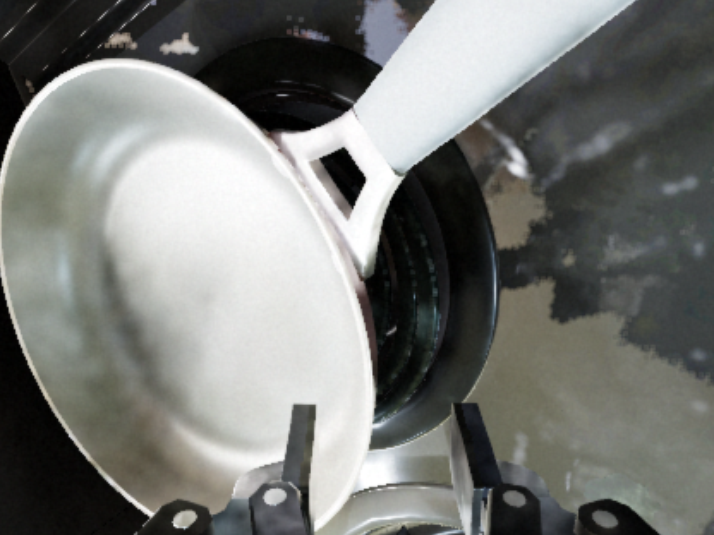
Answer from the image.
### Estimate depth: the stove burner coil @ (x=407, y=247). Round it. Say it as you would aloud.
twenty-two centimetres

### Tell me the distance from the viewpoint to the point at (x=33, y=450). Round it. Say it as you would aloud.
thirty-four centimetres

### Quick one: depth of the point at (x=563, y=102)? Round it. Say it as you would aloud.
nineteen centimetres

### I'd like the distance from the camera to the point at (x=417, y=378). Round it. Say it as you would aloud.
twenty-three centimetres

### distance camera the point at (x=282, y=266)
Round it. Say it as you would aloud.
twenty-four centimetres

